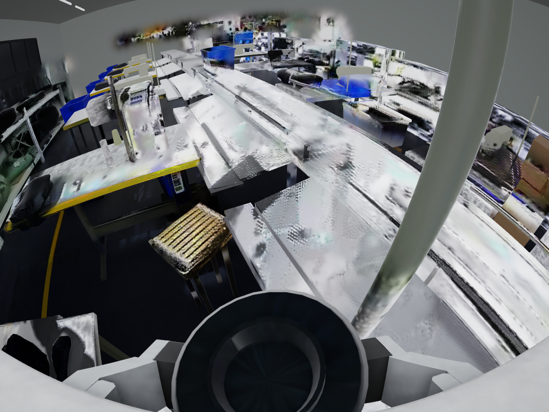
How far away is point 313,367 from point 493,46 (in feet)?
0.354

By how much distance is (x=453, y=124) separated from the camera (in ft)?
0.245

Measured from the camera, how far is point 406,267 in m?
0.125

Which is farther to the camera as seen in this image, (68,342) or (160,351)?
(68,342)

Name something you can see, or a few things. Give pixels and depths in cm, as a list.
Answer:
- stand (485, 50): 5.3 cm

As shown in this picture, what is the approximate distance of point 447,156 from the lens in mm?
82

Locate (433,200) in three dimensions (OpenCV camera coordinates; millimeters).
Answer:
(68, -2, 96)

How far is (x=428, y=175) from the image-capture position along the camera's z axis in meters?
0.093

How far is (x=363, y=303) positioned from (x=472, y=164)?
0.404ft

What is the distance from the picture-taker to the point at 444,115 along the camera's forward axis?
7.6cm

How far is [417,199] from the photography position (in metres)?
0.103

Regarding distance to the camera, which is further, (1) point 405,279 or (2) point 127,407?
(1) point 405,279

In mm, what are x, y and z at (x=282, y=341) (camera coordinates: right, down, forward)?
(2, 31, 53)

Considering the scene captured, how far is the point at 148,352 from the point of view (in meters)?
0.063

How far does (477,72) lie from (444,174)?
0.043 metres

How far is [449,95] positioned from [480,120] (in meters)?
0.015

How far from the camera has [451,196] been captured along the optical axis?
0.301ft

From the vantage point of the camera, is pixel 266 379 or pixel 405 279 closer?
pixel 266 379
